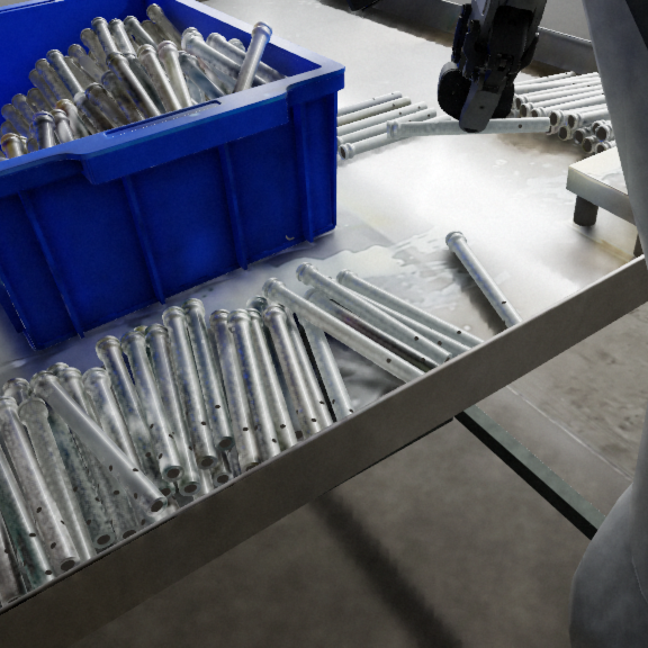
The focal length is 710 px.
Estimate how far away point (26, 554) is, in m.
0.325
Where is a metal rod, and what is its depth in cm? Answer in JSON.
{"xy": [179, 88], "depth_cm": 51.3}
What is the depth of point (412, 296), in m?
0.499
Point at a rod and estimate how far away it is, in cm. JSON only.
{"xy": [243, 322], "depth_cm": 43.4}
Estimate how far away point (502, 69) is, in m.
0.491
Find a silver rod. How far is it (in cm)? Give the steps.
Position in the image: (393, 129)
Edges: (387, 130), (549, 126)
Apparent span = sqrt((549 - 387)^2 + (130 - 126)^2) = 162 px
Real span: about 12.7 cm
Distance = focal length * real span / apparent span = 710 * 12.7 / 162 = 55.7 cm
